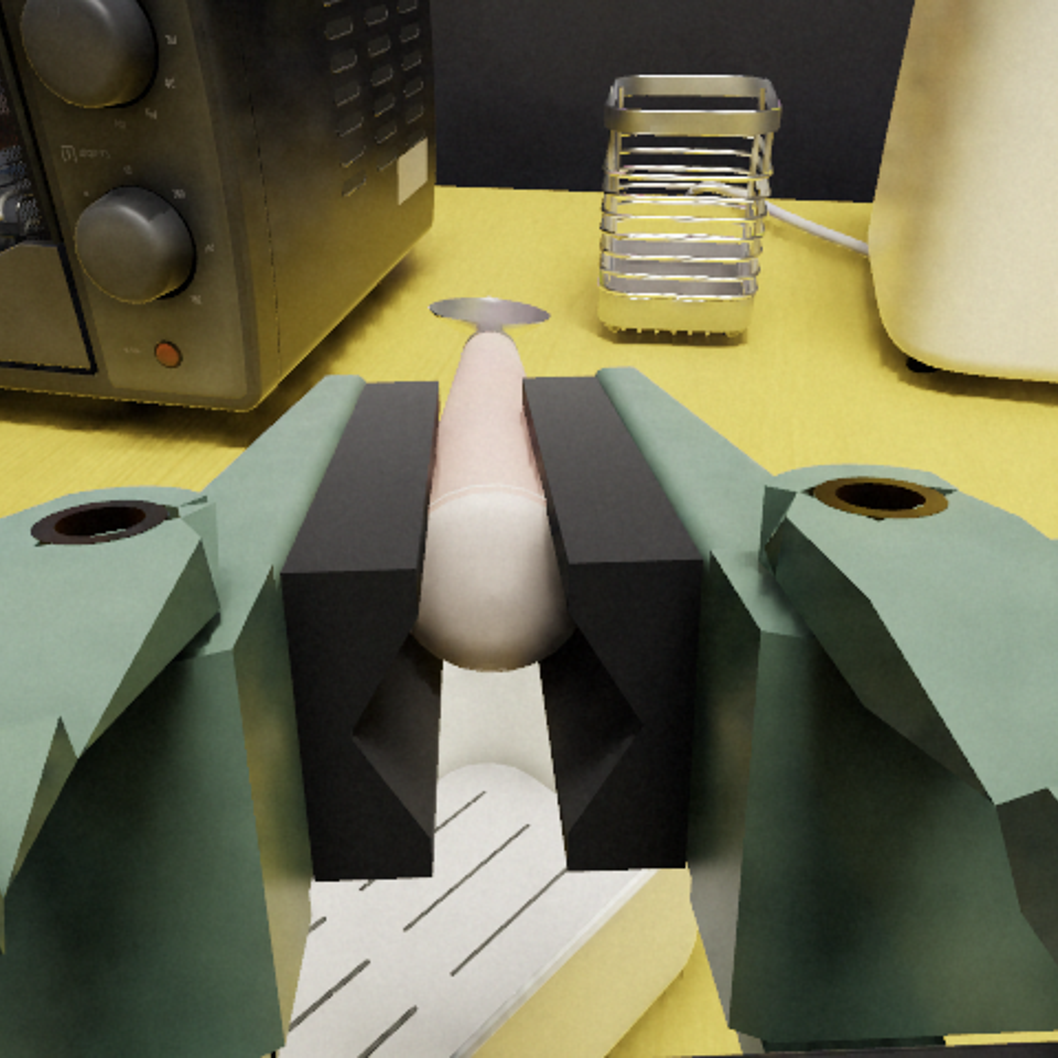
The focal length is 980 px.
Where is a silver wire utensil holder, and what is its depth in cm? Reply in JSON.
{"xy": [719, 265], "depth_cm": 52.9}
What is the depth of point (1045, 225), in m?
0.365
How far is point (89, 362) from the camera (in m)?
0.371
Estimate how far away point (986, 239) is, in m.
0.374
